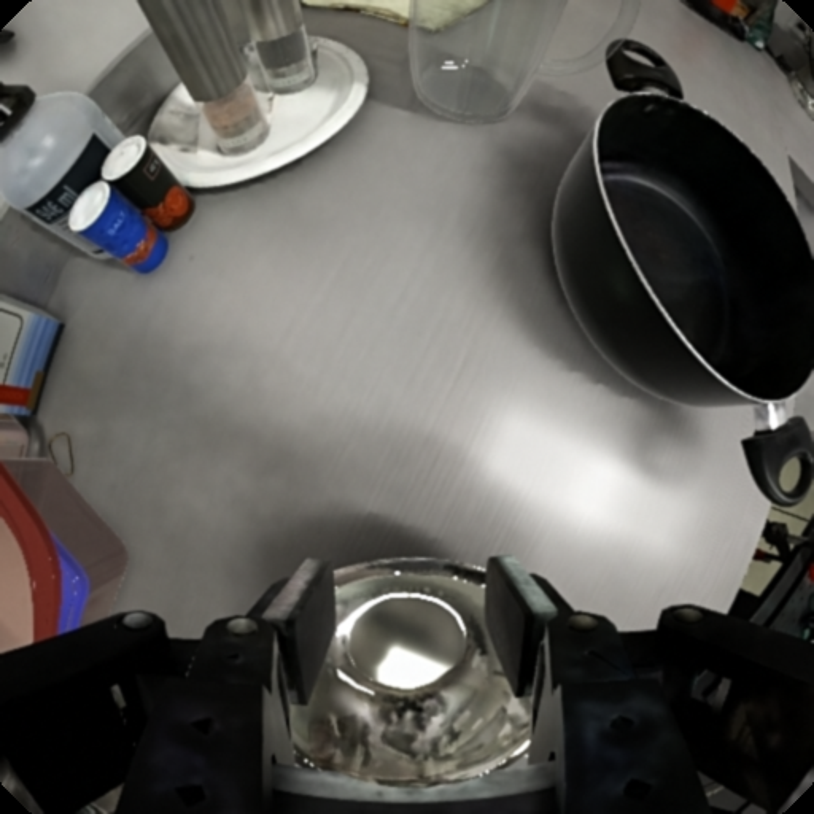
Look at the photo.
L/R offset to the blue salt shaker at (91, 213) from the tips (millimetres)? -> Left by 216 millimetres.
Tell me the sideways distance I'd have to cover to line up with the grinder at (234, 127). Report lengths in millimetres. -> Left by 144 millimetres.
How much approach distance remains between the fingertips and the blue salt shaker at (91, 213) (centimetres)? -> 6.8 centimetres.
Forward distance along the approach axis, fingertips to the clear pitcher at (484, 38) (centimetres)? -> 6.1 centimetres.
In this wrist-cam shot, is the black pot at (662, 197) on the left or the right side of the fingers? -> Right.
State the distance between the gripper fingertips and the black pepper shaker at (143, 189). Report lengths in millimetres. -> 303 millimetres.
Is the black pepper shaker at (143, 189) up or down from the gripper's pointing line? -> Up.
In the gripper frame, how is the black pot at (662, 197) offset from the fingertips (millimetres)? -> Right by 252 millimetres, then up by 265 millimetres, then forward by 171 millimetres.
